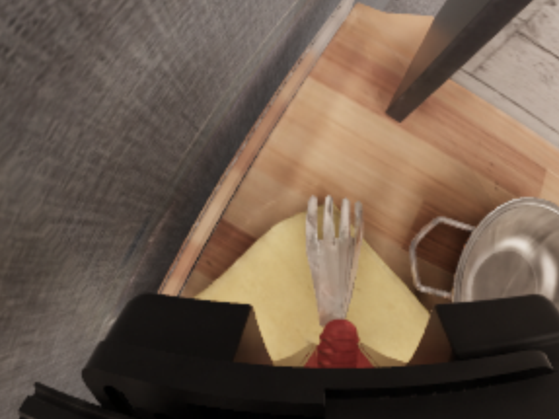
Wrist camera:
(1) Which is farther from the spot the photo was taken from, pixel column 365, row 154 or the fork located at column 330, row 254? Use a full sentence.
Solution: Of pixel column 365, row 154 and the fork located at column 330, row 254, the more remote from the camera is pixel column 365, row 154.
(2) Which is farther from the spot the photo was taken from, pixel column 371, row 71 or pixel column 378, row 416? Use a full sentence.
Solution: Of pixel column 371, row 71 and pixel column 378, row 416, the more remote from the camera is pixel column 371, row 71.
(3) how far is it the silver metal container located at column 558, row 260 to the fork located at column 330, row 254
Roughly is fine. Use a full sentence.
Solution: The real-world distance between the silver metal container located at column 558, row 260 and the fork located at column 330, row 254 is approximately 14cm.
